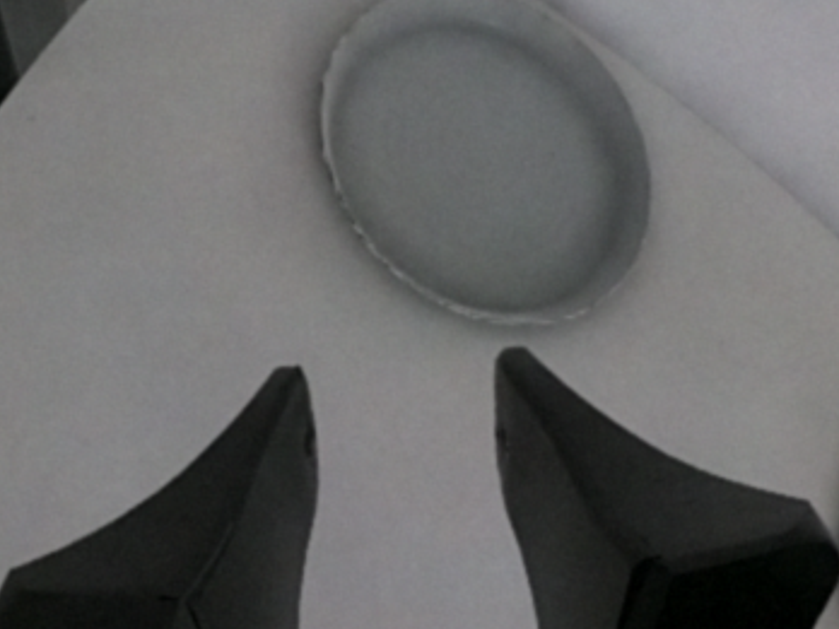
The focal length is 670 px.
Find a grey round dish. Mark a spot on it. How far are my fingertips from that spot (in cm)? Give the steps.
Where the fingertips would meet: at (403, 404), depth ≈ 12.1 cm
Grey round dish: at (546, 189), depth ≈ 34.2 cm
Forward = object depth - fingertip depth = 34.2 - 12.1 = 22.1 cm
Right of the fingertips ≈ 8.1 cm
Down from the fingertips ≈ -7.2 cm
Total distance = √(forward² + right² + down²) = √(22.1² + 8.1² + (-7.2)²) = 24.6 cm
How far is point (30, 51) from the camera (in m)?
0.72
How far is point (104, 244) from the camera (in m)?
0.27
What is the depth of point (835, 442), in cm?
38.4
